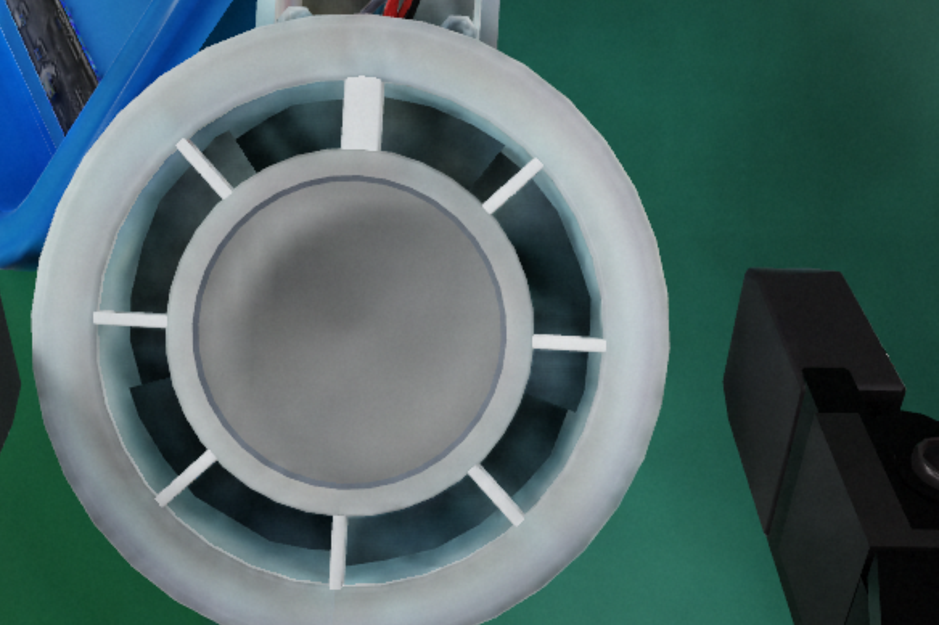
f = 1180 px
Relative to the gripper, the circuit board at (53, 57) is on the left.
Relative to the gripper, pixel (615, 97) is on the right.
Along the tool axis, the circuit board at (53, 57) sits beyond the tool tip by 244 millimeters.
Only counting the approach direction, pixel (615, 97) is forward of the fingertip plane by 136 millimeters.
